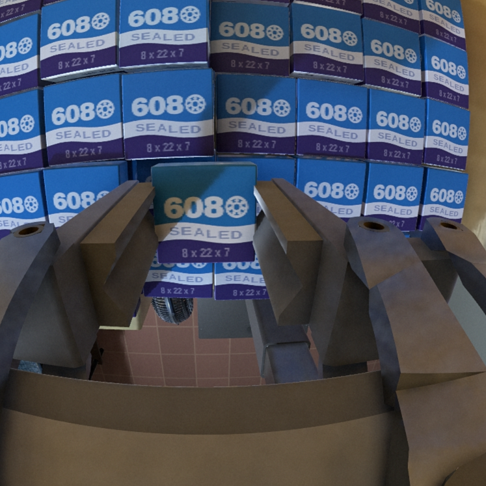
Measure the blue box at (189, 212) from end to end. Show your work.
True size ≈ 3.6 cm
Edge pixels: (153, 213), (256, 211)
Size in pixels = √((256 − 153)² + (213 − 211)²) = 103 px
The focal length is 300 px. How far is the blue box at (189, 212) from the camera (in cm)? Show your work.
Distance = focal length × true size / size in pixels = 300 × 3.6 / 103 = 10.5 cm
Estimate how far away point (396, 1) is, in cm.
10.2
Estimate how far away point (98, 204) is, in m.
0.080
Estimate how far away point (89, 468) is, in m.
0.017
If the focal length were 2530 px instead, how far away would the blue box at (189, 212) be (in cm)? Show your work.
Distance = focal length × true size / size in pixels = 2530 × 3.6 / 103 = 88.4 cm
